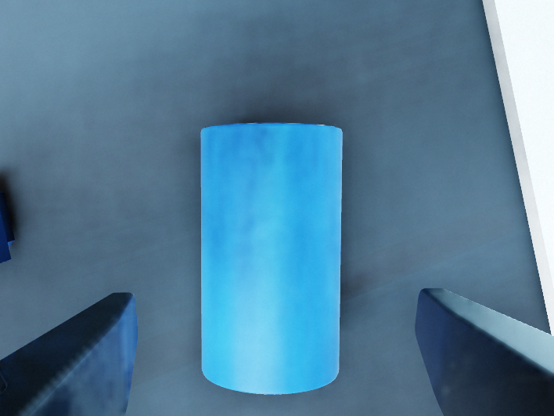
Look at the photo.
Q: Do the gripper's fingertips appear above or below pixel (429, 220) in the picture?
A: Below.
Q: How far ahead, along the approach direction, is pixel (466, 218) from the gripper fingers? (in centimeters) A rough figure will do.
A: 4
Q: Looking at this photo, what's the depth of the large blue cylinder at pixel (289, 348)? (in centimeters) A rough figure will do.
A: 12
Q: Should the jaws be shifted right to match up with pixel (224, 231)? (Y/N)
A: N.
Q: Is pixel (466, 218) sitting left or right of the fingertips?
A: right
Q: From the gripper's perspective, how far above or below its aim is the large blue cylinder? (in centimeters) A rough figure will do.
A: 1 down
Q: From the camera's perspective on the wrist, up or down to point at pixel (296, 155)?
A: up
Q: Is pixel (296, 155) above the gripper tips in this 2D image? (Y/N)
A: Y.
